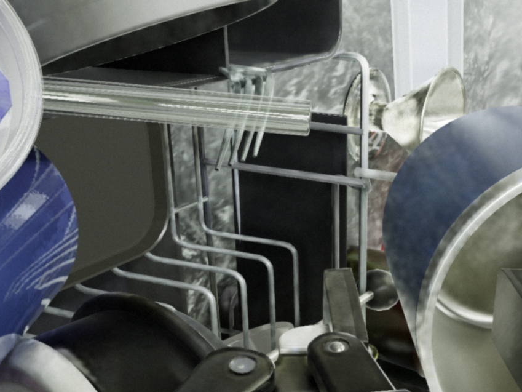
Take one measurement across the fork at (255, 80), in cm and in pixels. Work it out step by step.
Actual size ≈ 1.6 cm
Edge pixels: (228, 78), (273, 82)
Size in the image = sqrt((273 - 228)^2 + (82 - 78)^2) = 45 px
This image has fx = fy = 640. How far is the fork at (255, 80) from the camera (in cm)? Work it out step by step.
Depth = focal length * actual size / size in the image = 640 * 1.6 / 45 = 22.8 cm
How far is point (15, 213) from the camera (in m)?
0.185
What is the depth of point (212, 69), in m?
0.233
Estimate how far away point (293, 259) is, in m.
0.361
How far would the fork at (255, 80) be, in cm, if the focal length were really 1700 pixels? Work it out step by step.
Depth = focal length * actual size / size in the image = 1700 * 1.6 / 45 = 60.4 cm
